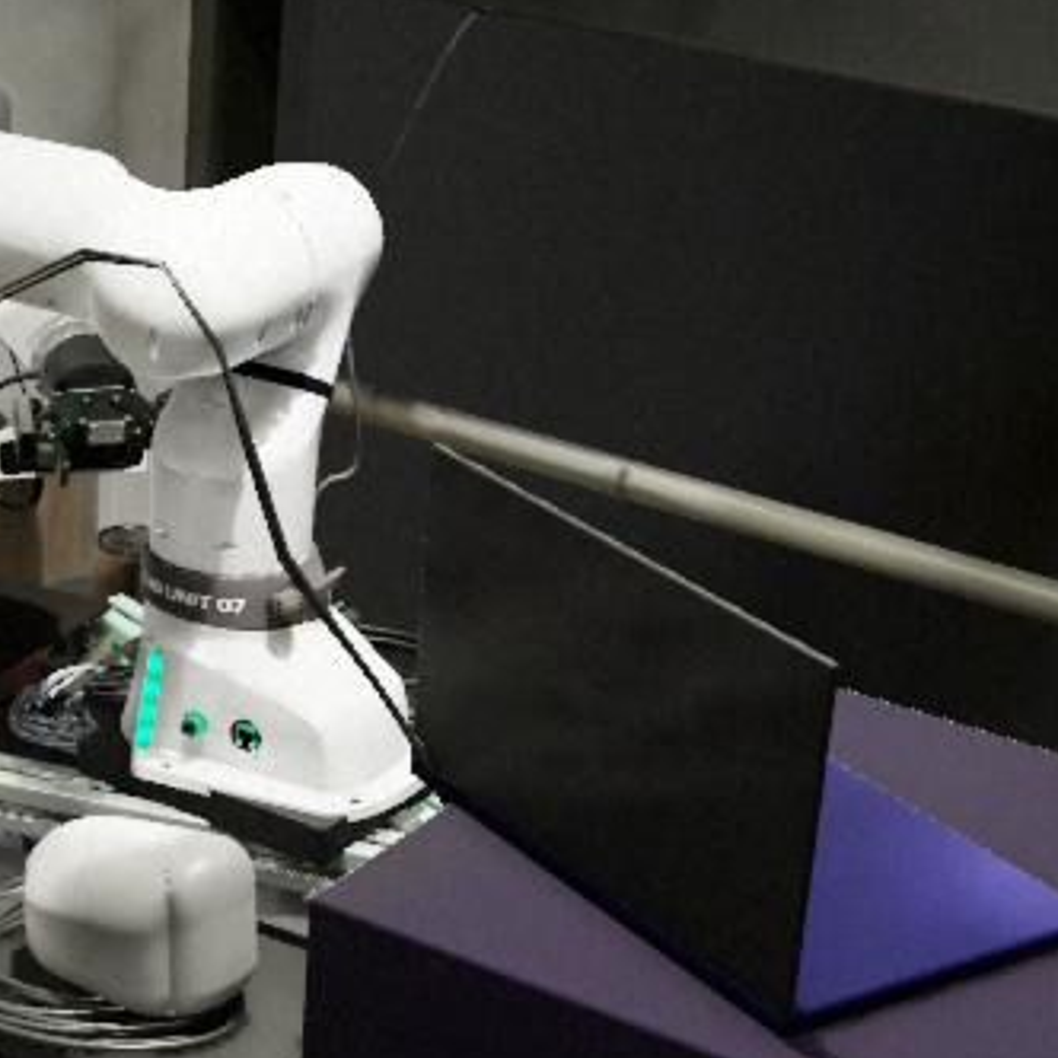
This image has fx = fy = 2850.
### Edge to edge, how wide is the white rounded container?
0.15 meters

### In the real world, how long is the laptop at (775, 846)?
0.40 meters

